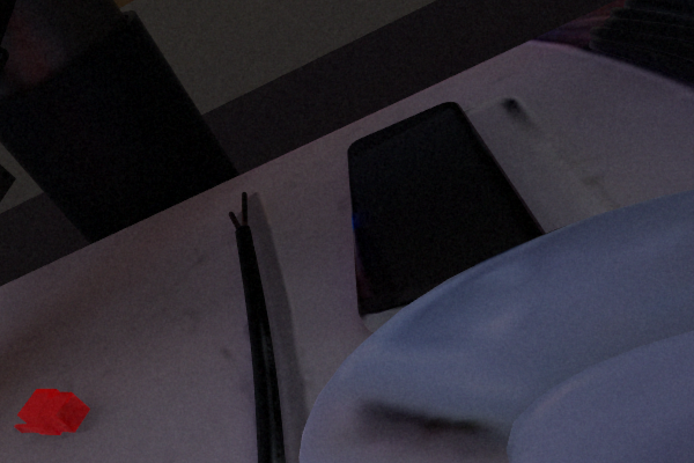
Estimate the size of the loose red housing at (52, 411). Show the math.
Physical span ≈ 3.4 cm
Edge pixels: (21, 409), (86, 415)
Span in the image = √((86 - 21)² + (415 - 409)²) = 65 px
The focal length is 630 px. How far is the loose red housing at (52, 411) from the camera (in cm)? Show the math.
Distance = focal length × physical span / span in the image = 630 × 3.4 / 65 = 33.0 cm
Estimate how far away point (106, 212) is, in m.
0.537
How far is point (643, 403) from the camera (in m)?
0.128
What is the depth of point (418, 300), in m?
0.204
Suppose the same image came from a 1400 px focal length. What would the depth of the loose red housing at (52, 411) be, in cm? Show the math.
Distance = focal length × physical span / span in the image = 1400 × 3.4 / 65 = 73.2 cm
